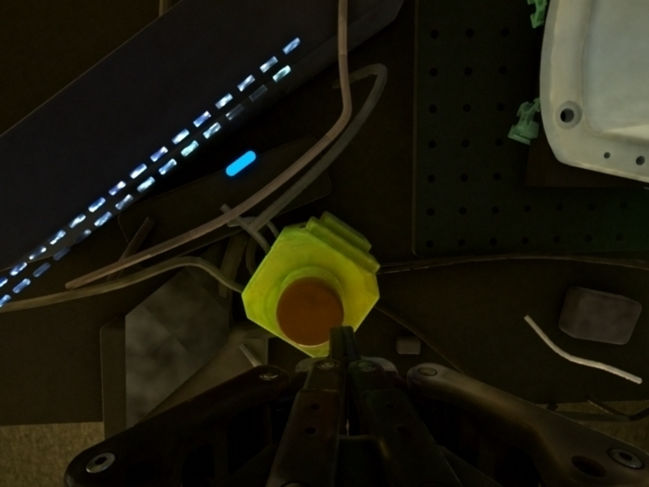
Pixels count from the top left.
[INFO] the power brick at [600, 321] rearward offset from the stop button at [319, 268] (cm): 6.2
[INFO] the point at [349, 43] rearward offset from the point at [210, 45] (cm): 3.7
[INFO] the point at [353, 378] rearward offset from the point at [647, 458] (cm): 3.4
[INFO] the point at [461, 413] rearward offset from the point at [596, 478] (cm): 3.8
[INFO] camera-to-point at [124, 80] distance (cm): 21.4
